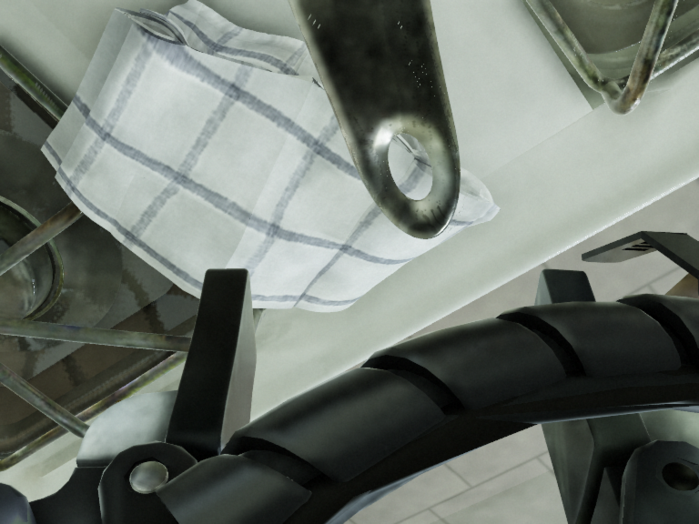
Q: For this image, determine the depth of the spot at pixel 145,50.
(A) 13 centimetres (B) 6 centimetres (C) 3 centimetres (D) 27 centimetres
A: (D) 27 centimetres
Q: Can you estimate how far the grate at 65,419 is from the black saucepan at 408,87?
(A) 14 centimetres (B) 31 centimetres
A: (B) 31 centimetres
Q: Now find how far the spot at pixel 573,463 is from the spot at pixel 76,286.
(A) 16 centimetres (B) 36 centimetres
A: (B) 36 centimetres
